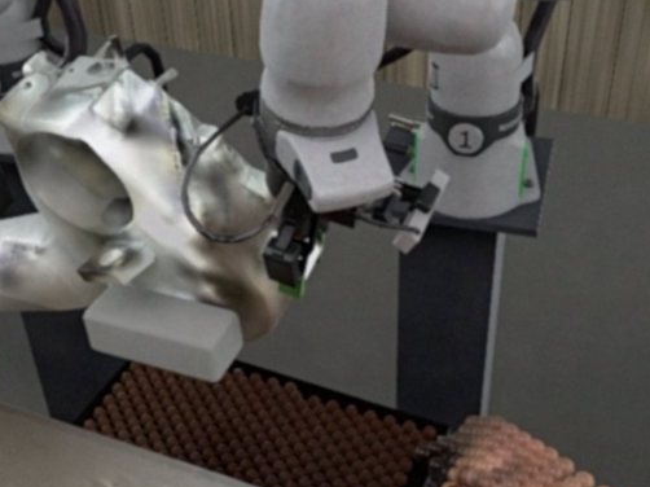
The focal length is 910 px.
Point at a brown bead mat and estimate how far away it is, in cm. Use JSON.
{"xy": [188, 416], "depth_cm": 132.0}
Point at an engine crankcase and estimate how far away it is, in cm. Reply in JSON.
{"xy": [99, 179], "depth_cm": 92.1}
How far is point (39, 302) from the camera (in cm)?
98.6
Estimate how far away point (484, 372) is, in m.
1.372
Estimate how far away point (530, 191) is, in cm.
120.2
